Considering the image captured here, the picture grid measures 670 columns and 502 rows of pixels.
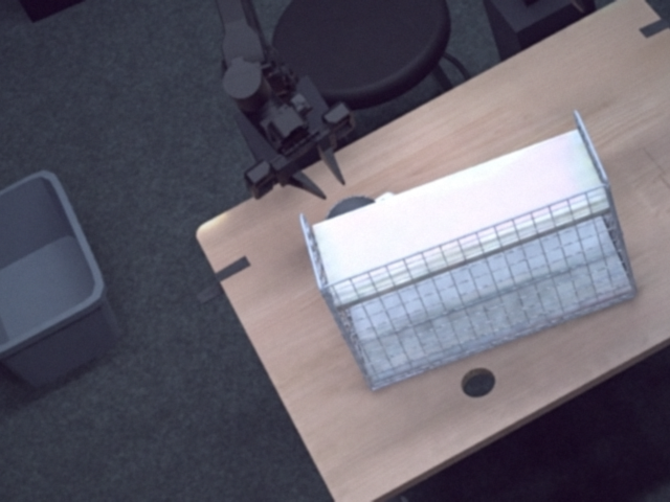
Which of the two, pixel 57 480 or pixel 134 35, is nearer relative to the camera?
pixel 57 480

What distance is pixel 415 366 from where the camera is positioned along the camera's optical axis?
98.07 inches

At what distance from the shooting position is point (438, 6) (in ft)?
10.693

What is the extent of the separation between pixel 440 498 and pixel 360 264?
880 millimetres

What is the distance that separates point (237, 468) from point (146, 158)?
846 millimetres

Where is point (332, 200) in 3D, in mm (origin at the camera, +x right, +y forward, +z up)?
(-4, 2738, 79)

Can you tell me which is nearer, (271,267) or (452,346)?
(452,346)

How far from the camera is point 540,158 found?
2406mm

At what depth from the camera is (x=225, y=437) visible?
3.350 m

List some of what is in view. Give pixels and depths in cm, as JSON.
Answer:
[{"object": "wire rack", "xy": [454, 265], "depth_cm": 234.3}]

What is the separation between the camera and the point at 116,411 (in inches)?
136.18

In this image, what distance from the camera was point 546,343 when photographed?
8.112 ft

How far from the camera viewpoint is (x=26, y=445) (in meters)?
3.472

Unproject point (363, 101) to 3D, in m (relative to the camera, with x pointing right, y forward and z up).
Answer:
(0.052, 3.205, 0.270)

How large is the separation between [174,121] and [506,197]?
162.8 cm

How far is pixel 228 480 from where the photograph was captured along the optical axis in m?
3.291

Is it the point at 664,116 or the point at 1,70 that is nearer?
the point at 664,116

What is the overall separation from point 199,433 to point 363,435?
3.144 ft
